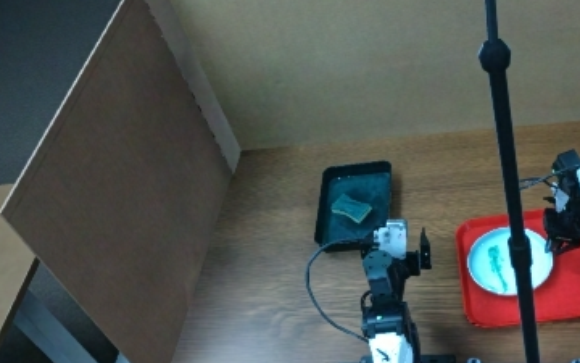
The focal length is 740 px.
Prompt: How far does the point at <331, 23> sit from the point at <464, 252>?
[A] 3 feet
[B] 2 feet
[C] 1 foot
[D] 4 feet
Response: B

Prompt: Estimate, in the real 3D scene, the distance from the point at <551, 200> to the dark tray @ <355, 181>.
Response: 2 feet.

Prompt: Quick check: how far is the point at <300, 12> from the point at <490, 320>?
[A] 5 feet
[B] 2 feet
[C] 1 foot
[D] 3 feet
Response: D

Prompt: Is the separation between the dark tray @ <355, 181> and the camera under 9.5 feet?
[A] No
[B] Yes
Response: B

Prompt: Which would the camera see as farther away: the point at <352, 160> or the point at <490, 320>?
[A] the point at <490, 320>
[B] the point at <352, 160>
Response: B

